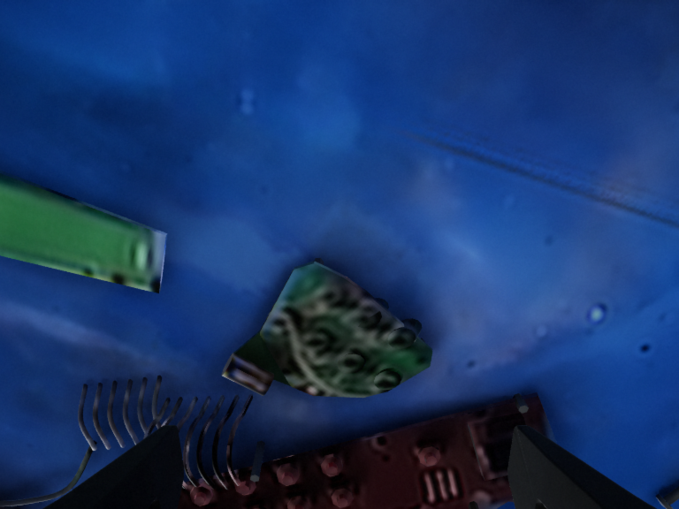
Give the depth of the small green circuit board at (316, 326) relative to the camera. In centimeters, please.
Its depth is about 14.1 centimeters.

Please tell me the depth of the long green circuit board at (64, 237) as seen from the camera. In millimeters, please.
Approximately 124 millimeters.

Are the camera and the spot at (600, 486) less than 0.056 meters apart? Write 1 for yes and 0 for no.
0

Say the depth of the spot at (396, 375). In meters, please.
The camera is 0.149 meters from the spot at (396, 375).

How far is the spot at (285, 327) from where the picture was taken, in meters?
0.140 meters from the camera.

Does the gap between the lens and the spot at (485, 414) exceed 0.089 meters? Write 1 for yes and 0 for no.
1

